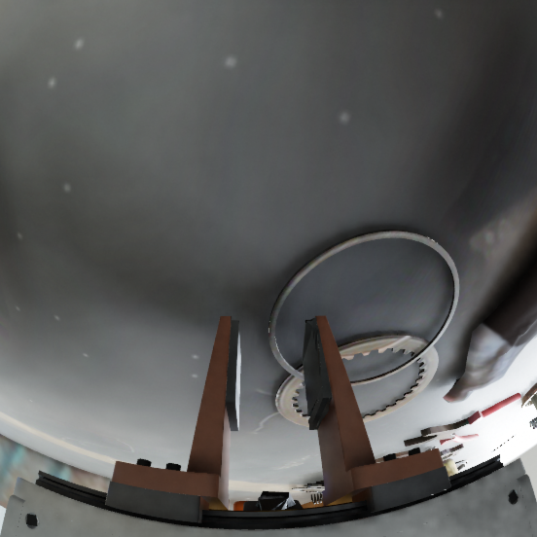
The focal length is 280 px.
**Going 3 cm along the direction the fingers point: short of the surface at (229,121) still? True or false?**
False.

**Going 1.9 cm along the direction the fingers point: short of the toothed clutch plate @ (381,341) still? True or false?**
False.

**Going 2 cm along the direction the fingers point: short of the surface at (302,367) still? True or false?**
False.

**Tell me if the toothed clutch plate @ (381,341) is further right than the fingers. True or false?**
True.

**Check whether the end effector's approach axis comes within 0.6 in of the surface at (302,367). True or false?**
False.

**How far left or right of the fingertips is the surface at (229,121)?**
15 mm to the left.

